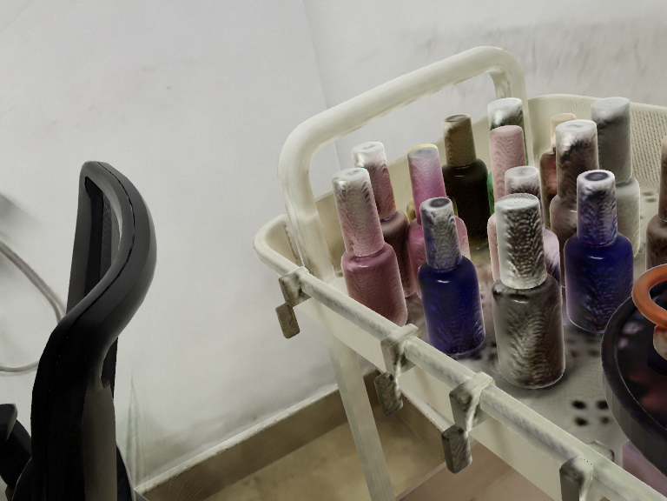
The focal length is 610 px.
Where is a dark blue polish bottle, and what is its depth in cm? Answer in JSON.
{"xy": [451, 330], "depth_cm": 27.1}
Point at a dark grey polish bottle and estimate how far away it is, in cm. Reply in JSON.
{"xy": [535, 355], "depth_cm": 24.1}
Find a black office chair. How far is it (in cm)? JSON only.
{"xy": [65, 403], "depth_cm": 28.9}
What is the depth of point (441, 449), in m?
1.254
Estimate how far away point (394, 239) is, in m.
0.313
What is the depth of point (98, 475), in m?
0.324
